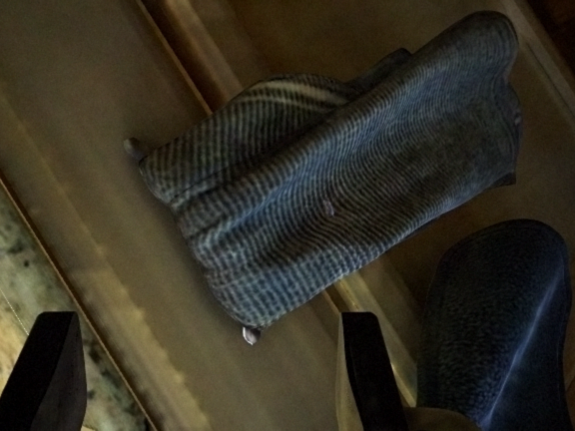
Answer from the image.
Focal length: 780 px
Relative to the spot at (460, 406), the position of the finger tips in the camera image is higher.
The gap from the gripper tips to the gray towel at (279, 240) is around 26 cm.
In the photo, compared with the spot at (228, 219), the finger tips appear lower.
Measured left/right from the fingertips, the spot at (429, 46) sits 13 cm to the right.
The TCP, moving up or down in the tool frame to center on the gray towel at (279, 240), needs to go 9 cm down.
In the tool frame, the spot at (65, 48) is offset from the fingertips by 9 cm to the left, 0 cm up and 29 cm forward.
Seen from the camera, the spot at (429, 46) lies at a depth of 52 cm.
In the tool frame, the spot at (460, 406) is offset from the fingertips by 12 cm to the right, 18 cm down and 23 cm forward.
